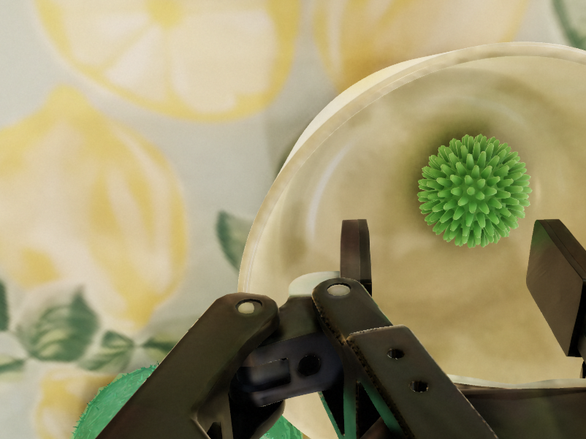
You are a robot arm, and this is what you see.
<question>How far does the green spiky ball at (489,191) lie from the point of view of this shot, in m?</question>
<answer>About 0.194 metres from the camera.</answer>
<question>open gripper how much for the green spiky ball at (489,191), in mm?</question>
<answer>It's about 38 millimetres across.</answer>
